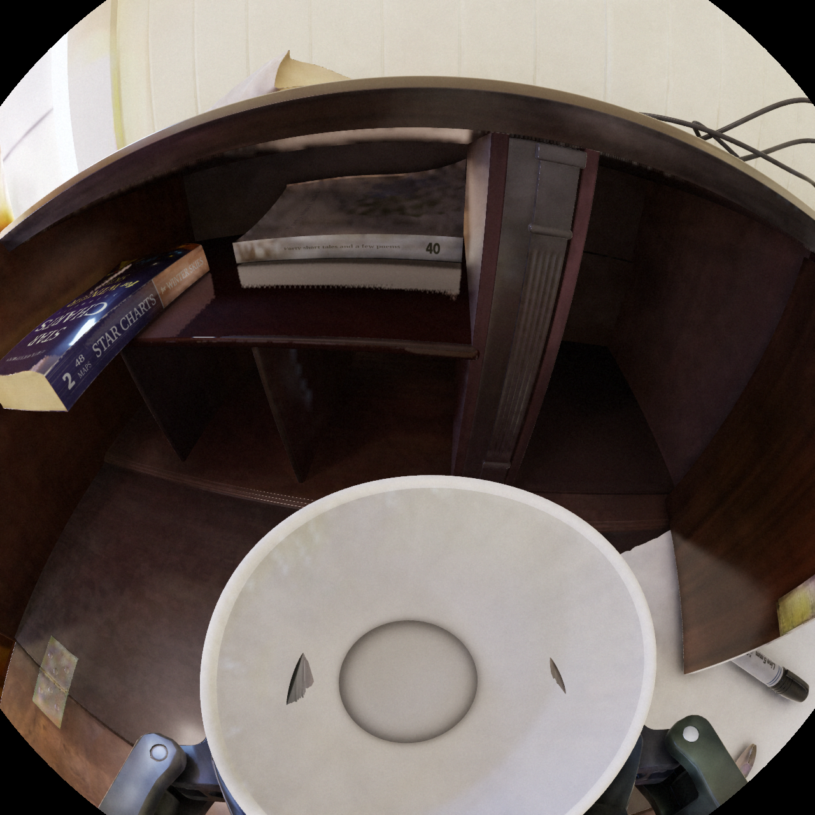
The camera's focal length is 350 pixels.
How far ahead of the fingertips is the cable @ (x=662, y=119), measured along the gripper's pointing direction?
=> around 0.079 meters
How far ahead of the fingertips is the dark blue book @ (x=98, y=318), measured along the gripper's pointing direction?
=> around 0.075 meters
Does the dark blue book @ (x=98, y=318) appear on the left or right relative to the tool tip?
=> left
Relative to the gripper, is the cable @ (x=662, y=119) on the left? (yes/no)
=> no
